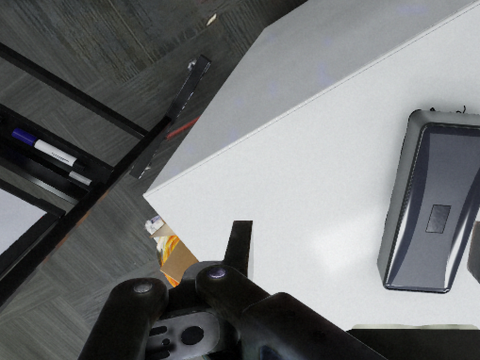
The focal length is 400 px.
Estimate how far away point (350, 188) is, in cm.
27.5
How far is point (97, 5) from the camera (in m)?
1.21
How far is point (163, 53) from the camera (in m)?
1.27
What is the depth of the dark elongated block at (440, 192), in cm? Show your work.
Real span ≈ 12.4 cm
Edge pixels: (417, 292), (460, 111)
Span in pixels = √((460 − 417)² + (292 − 111)²) = 186 px
Distance from the camera = focal length × real span ÷ span in pixels = 400 × 12.4 ÷ 186 = 26.7 cm
